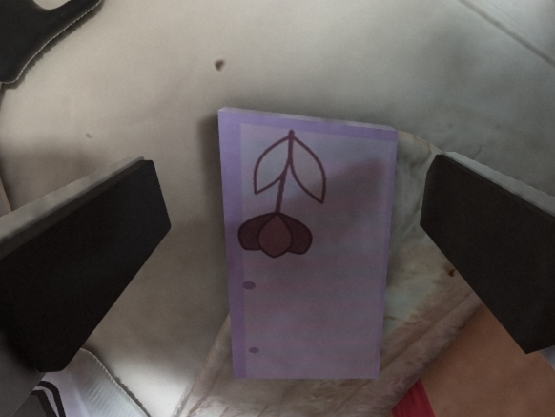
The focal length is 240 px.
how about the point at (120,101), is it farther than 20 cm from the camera nope
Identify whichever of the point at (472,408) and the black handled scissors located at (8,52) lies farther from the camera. the point at (472,408)
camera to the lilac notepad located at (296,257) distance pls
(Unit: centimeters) 11.2 cm
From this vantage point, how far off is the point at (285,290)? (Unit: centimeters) 12.3 cm
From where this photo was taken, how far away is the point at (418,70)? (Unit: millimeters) 82 mm
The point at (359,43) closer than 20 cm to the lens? yep
